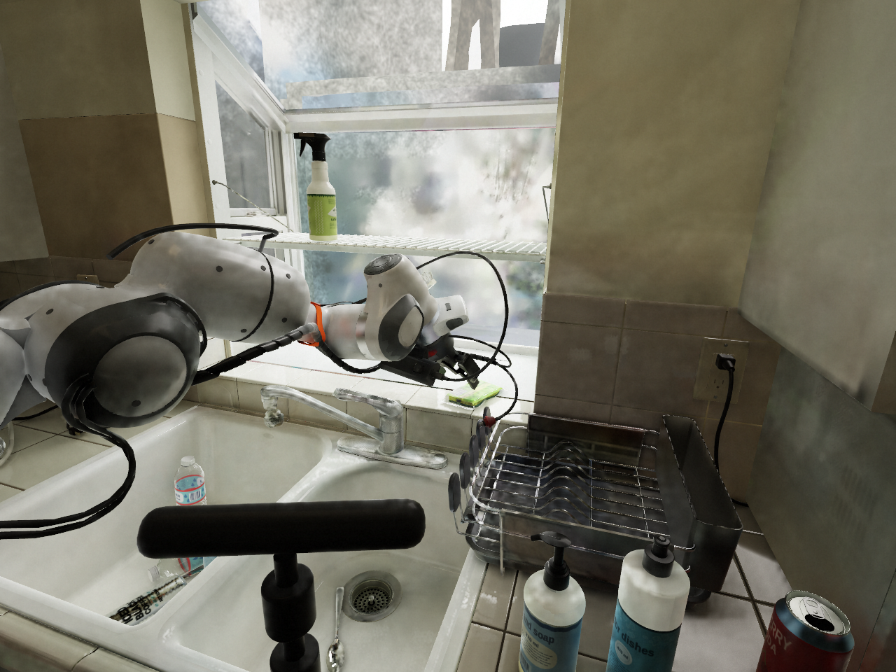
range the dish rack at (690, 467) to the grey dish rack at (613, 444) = 0.135 m
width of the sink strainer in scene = 0.083 m
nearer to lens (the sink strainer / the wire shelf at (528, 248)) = the sink strainer
